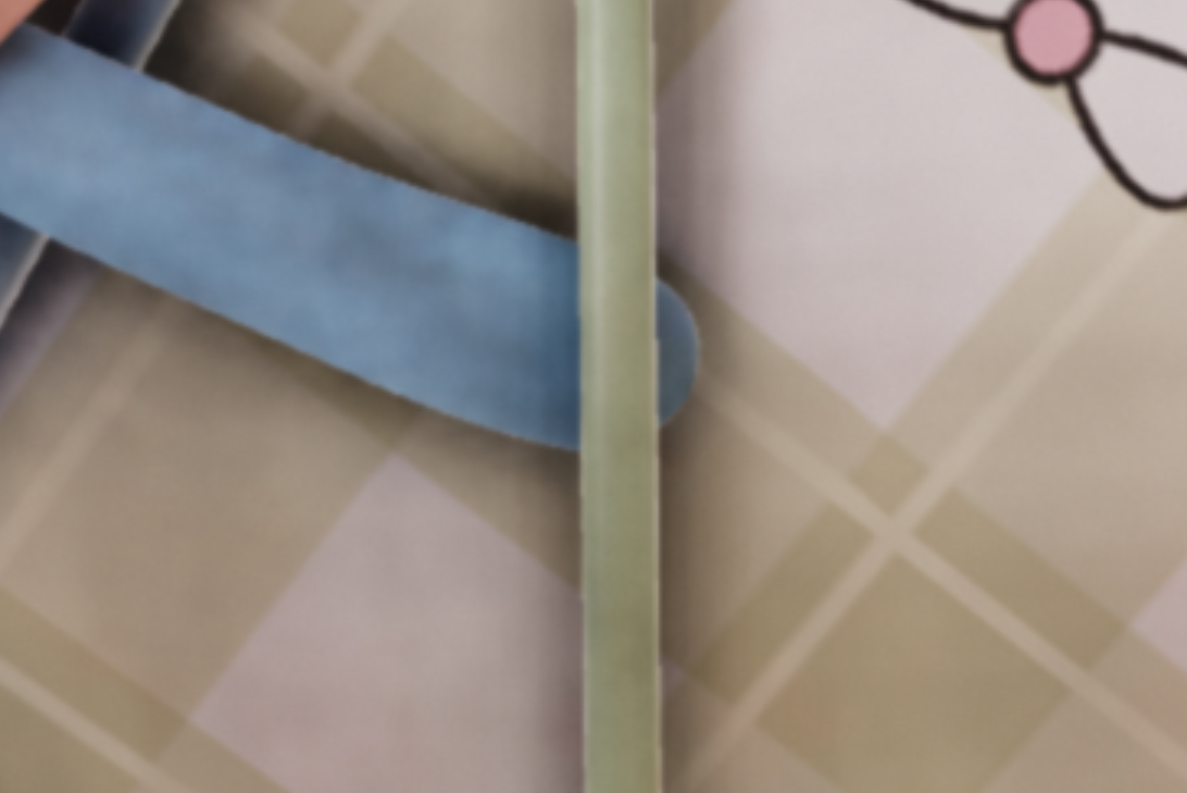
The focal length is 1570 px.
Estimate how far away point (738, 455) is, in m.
0.147
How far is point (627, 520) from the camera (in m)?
0.133
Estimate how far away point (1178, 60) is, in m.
0.140
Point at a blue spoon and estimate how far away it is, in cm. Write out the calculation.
Position in the image: (135, 190)
Edges: (219, 313), (289, 137)
Size in the image = sqrt((289 - 219)^2 + (313 - 137)^2) = 189 px
True size ≈ 1.6 cm
Depth = focal length * true size / size in the image = 1570 * 1.6 / 189 = 13.3 cm
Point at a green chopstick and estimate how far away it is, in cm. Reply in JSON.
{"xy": [608, 367], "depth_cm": 12.9}
